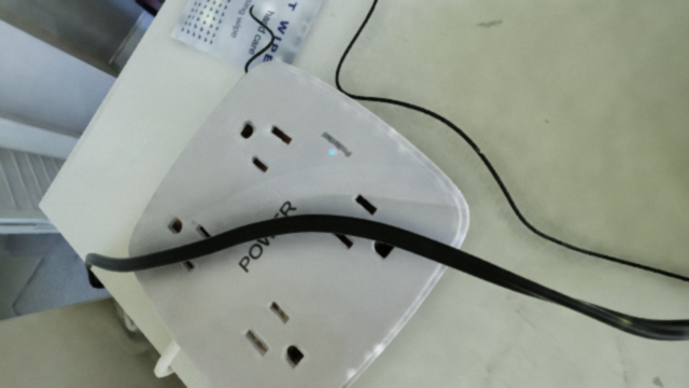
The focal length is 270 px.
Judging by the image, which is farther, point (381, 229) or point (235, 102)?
point (235, 102)

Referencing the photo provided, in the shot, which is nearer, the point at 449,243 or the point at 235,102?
the point at 449,243

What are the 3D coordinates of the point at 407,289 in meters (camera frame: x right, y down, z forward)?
(0.018, 0.027, 0.077)

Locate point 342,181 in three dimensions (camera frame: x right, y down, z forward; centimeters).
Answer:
(-0.1, -0.4, 8.5)

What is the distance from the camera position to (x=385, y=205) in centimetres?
8.1

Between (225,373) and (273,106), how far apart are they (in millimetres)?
91

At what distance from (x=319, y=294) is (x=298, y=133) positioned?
0.05 metres

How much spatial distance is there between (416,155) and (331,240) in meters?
0.04

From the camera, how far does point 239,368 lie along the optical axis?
0.09 meters

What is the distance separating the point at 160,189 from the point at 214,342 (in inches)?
2.34

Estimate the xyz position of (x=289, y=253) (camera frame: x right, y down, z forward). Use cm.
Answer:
(-1.8, 2.0, 8.8)

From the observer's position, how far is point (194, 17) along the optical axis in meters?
0.15

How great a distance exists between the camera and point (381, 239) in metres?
0.08

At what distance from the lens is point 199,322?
9.3 centimetres

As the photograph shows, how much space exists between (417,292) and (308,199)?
4.3 cm

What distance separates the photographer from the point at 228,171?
0.10 metres

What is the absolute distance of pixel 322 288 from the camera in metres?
0.08

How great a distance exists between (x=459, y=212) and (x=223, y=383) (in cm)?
9.3

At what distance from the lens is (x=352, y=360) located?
0.261ft

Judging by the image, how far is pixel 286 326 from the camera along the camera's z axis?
86mm
